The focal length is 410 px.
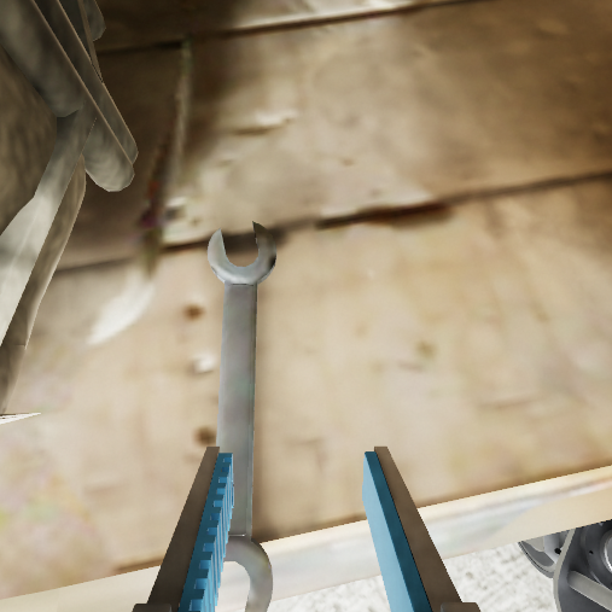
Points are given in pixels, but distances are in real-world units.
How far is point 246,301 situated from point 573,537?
637mm

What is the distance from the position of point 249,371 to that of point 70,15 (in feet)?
0.43

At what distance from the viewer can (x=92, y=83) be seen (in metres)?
0.12

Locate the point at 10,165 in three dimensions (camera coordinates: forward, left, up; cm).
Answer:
(9.6, 7.3, 3.5)

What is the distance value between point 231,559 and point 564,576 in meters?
0.61

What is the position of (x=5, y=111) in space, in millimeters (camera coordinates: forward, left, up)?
(91, 71, 46)

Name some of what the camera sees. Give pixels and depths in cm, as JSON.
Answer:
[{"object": "grey open-end wrench", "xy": [245, 552], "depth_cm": 13.2}]

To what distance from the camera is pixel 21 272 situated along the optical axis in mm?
105

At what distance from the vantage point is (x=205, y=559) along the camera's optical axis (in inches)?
3.22

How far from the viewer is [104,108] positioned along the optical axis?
129mm

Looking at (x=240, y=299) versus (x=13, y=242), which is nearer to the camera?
(x=13, y=242)

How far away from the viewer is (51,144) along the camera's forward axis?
0.360 ft

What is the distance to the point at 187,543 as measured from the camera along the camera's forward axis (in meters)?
0.09

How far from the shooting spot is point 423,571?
0.266ft

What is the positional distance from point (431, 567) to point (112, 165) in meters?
0.15

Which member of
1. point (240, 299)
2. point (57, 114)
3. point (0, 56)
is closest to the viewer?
point (0, 56)

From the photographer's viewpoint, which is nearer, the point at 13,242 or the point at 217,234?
the point at 13,242

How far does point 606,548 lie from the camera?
554 mm
